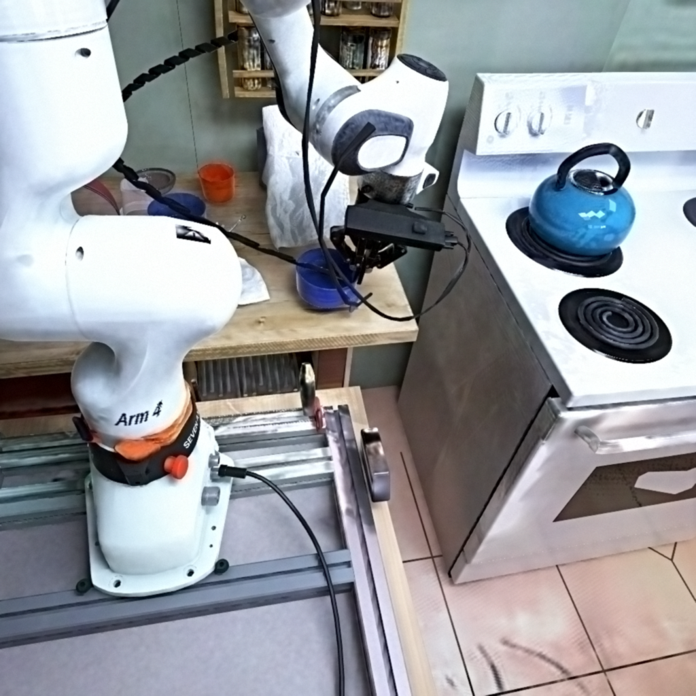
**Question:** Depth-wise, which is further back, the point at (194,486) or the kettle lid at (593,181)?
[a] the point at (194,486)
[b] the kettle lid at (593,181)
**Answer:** [b] the kettle lid at (593,181)

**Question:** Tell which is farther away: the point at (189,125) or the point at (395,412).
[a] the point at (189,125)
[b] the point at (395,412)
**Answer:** [b] the point at (395,412)

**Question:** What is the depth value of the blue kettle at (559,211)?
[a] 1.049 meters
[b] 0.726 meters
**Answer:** [a] 1.049 meters

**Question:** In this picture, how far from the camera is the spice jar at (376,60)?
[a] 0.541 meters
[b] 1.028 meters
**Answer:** [b] 1.028 meters

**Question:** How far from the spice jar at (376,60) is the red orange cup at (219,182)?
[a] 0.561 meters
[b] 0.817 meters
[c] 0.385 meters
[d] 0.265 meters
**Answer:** [c] 0.385 meters

